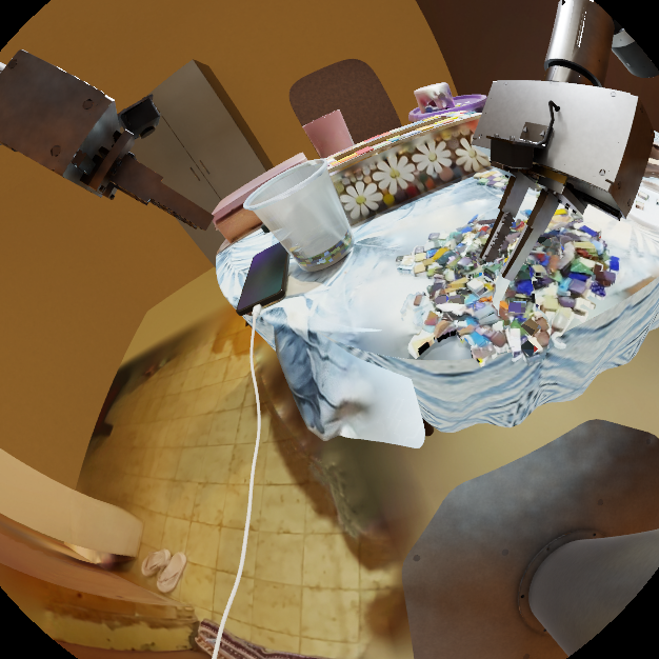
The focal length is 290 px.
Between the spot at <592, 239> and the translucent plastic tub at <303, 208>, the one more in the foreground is the spot at <592, 239>.
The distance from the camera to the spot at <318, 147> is 51.7 cm.
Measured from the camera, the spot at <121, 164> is 12.0 cm away.
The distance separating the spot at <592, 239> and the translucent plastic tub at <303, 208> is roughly 30.4 cm.
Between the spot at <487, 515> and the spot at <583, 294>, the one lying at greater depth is the spot at <487, 515>.
